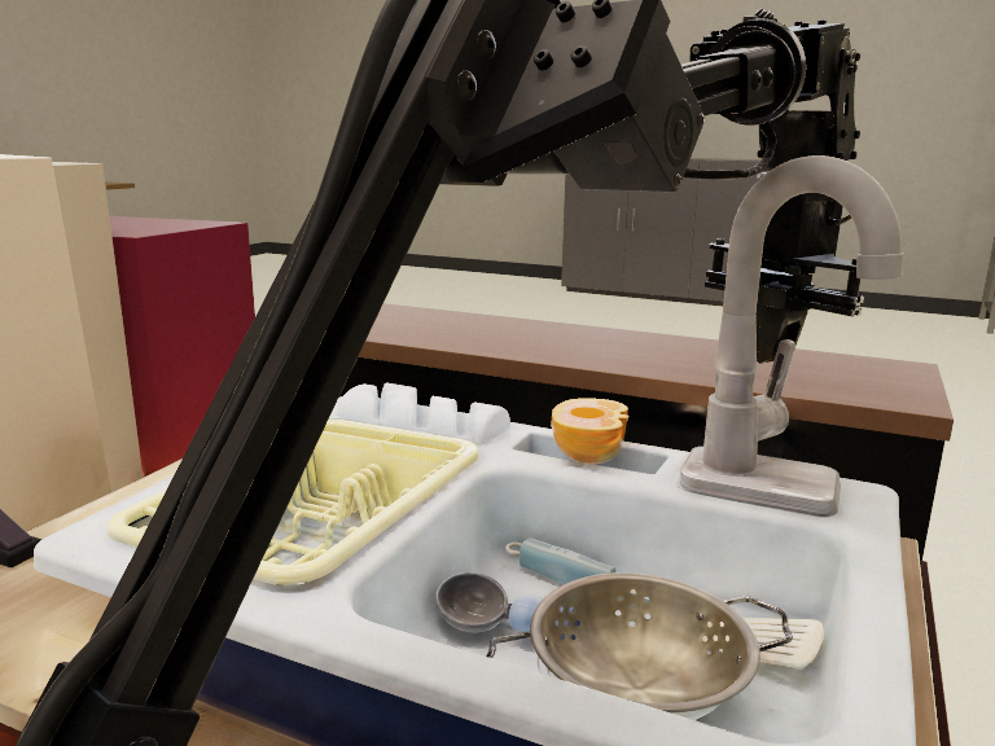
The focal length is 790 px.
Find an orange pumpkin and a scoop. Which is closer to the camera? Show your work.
Orange pumpkin: pixel (574, 429), depth ≈ 47.2 cm
Scoop: pixel (483, 605), depth ≈ 42.7 cm
Compare the depths: 42.7 < 47.2
Closer to the camera: scoop
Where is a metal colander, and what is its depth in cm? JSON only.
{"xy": [671, 661], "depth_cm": 37.8}
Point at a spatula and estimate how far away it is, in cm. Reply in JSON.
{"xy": [565, 560], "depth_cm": 45.7}
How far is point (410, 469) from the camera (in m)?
0.50
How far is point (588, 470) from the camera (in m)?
0.48
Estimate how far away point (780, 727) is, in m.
0.35
